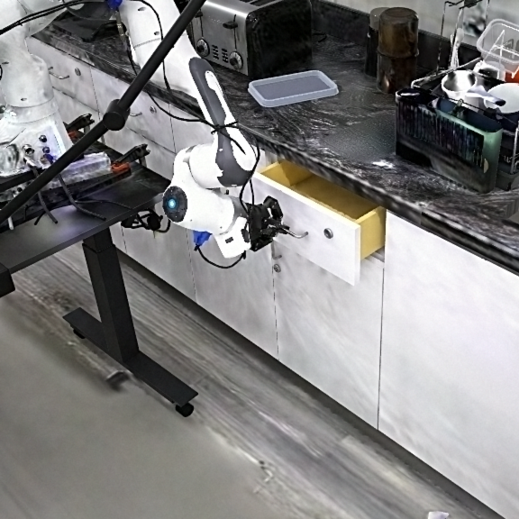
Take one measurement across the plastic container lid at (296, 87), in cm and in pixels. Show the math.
Physical size: about 22.4 cm
Opposite edges: (252, 95), (333, 81)
Size in the image = sqrt((333 - 252)^2 + (95 - 81)^2) = 82 px
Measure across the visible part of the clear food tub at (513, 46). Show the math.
Physical size: about 10.1 cm
Opposite edges: (496, 68), (514, 23)
Size in the image = sqrt((514 - 496)^2 + (68 - 23)^2) = 48 px
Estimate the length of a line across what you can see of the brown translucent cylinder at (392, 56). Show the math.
Physical size: about 10.4 cm
Opposite edges: (377, 56), (417, 57)
Size in the image = sqrt((417 - 377)^2 + (57 - 56)^2) = 40 px
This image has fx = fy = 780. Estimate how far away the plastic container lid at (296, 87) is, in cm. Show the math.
Distance from the camera = focal length * physical size / size in the image = 780 * 22.4 / 82 = 213.1 cm
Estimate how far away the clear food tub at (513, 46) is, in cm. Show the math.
Distance from the camera = focal length * physical size / size in the image = 780 * 10.1 / 48 = 164.1 cm
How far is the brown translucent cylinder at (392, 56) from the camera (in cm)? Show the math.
Distance from the camera = focal length * physical size / size in the image = 780 * 10.4 / 40 = 202.8 cm
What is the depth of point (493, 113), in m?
1.63
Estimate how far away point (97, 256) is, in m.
2.16
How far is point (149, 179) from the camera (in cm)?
196.2
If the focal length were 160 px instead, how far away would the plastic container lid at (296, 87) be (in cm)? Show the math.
Distance from the camera = focal length * physical size / size in the image = 160 * 22.4 / 82 = 43.7 cm
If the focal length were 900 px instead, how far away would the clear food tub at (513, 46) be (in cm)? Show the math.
Distance from the camera = focal length * physical size / size in the image = 900 * 10.1 / 48 = 189.4 cm
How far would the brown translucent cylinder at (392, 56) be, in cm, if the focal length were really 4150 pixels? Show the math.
Distance from the camera = focal length * physical size / size in the image = 4150 * 10.4 / 40 = 1079.0 cm
